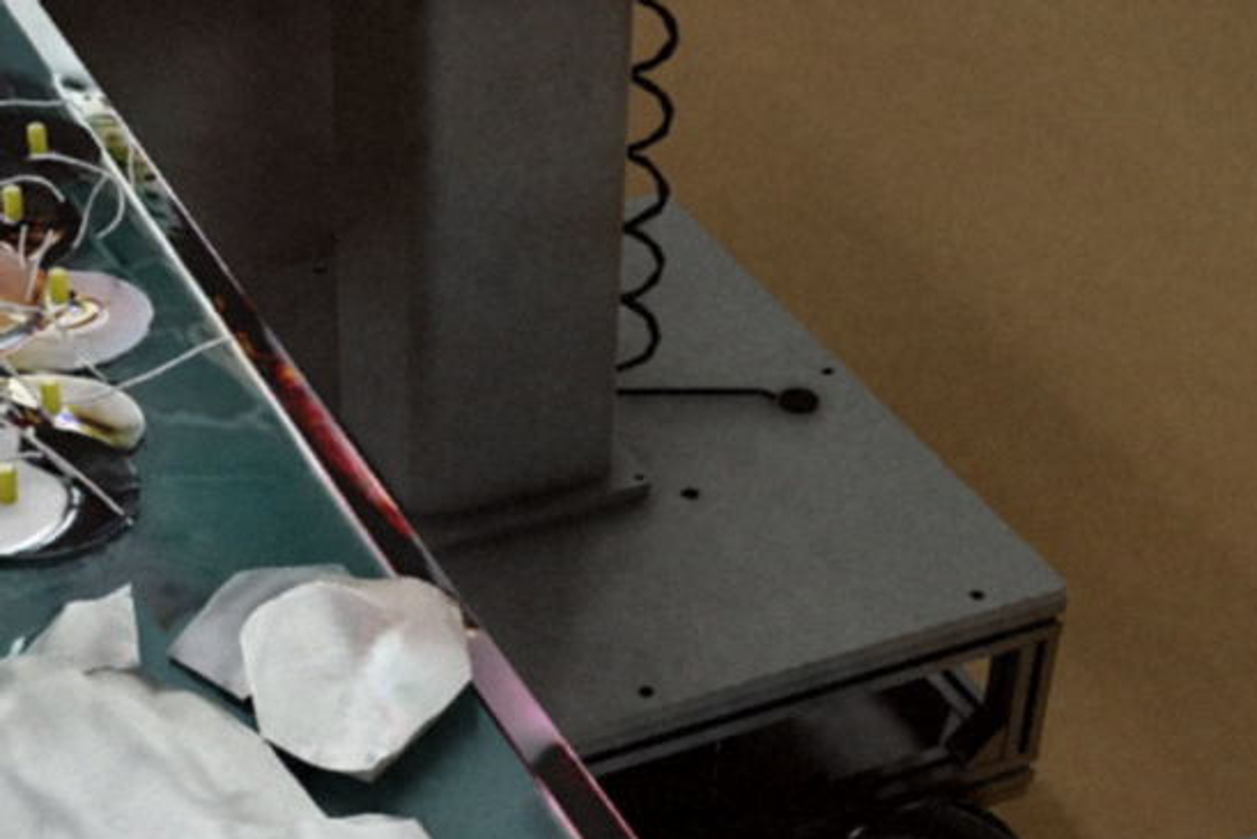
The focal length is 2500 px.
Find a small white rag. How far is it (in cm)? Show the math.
Location: (396, 653)
Edge pixels: (253, 697), (468, 651)
Apparent size = sqrt((468 - 253)**2 + (697 - 651)**2) = 220 px
Physical size ~ 7.1 cm
Distance from the camera = focal length * physical size / apparent size = 2500 * 7.1 / 220 = 80.7 cm
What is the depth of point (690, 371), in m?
1.736
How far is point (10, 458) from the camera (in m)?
0.891
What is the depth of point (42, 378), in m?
0.933
